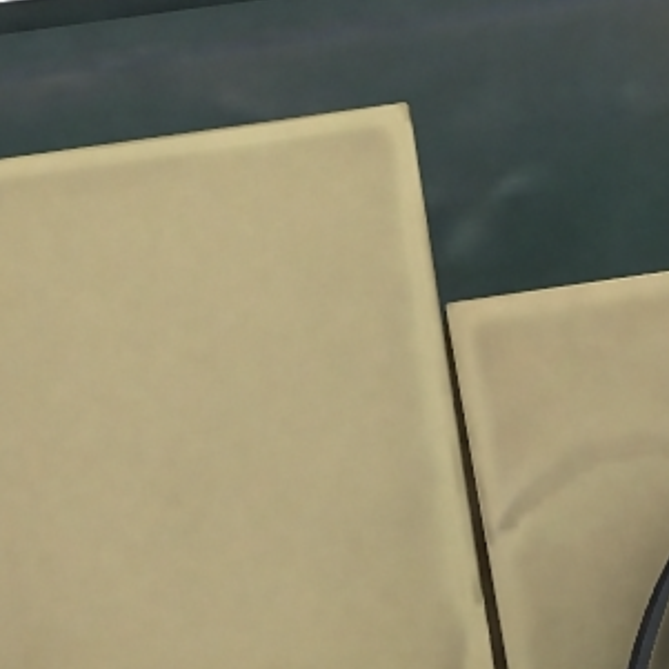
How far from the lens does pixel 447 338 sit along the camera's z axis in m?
0.569

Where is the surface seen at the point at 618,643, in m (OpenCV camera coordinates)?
(0.050, 0.054, 0.538)

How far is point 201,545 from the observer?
54.5cm

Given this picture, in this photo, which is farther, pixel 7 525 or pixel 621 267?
pixel 621 267

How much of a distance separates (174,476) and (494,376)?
6.0 cm

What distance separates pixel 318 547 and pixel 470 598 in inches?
1.11

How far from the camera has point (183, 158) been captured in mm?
571

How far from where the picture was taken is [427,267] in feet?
1.840

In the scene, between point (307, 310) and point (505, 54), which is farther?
point (505, 54)

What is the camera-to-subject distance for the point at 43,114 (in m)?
0.717

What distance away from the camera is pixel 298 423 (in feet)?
1.810

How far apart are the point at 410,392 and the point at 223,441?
0.113 feet

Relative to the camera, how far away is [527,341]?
55.8 cm

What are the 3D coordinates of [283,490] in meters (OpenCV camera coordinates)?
(-0.009, 0.028, 0.547)

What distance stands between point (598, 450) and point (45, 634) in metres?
0.103

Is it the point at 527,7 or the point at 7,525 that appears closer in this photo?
the point at 7,525

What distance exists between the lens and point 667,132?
0.710 meters

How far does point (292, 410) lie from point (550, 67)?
0.624 feet

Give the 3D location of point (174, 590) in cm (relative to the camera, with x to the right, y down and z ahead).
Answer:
(-2.8, 4.5, 54.2)

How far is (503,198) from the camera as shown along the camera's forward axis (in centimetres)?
70.6

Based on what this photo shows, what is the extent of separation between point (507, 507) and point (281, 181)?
0.246 feet
